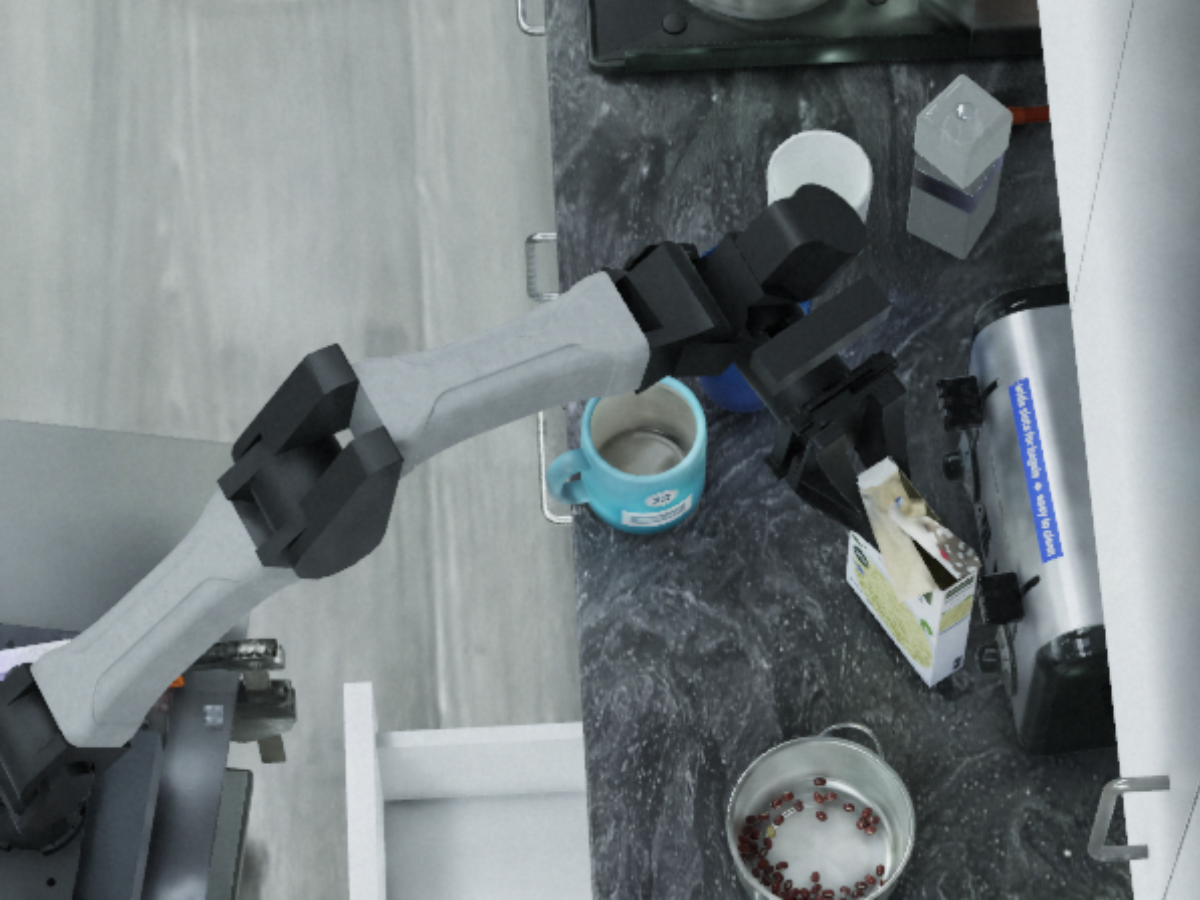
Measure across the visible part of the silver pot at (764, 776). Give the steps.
True size ≈ 12.0 cm
Edge pixels: (727, 810), (914, 810)
Apparent size = 914 − 727 = 187 px
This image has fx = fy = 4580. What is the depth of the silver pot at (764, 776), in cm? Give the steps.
Distance = focal length × true size / apparent size = 4580 × 12.0 / 187 = 293.9 cm
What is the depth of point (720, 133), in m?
3.204
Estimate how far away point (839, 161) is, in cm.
313.6
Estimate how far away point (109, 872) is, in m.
3.026
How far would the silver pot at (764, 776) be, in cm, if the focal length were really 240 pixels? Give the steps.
Distance = focal length × true size / apparent size = 240 × 12.0 / 187 = 15.4 cm
